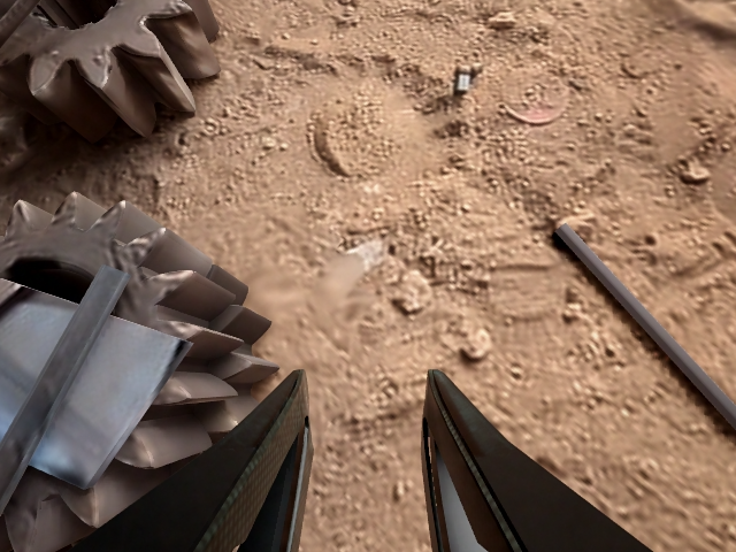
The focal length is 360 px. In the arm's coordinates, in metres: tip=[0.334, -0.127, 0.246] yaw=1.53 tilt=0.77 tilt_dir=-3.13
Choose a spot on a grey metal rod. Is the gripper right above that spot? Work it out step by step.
Grey metal rod: at (671, 351)
Going straight down, the gripper lands at: (379, 386)
Gap right in the picture ≈ 0.201 m
Gap up in the picture ≈ 0.022 m
Picture right, in the arm's axes = (cos(yaw), sin(yaw)) = (cos(1.53), sin(1.53)) = (0.041, 0.999)
Picture up, in the arm's axes = (-sin(yaw), cos(yaw)) = (-0.999, 0.041)
Move = gap right × picture right + gap up × picture up = 0.201 × (0.041, 0.999) + 0.022 × (-0.999, 0.041) = (-0.014, 0.202) m
Goal = tip + move = (0.334, -0.127) + (-0.014, 0.202) = (0.320, 0.075) m
Distance to move = √((-0.014)² + 0.202²) = 0.202 m
Lined up (within 0.02 m)? 0.202 ≥ 0.02, so no
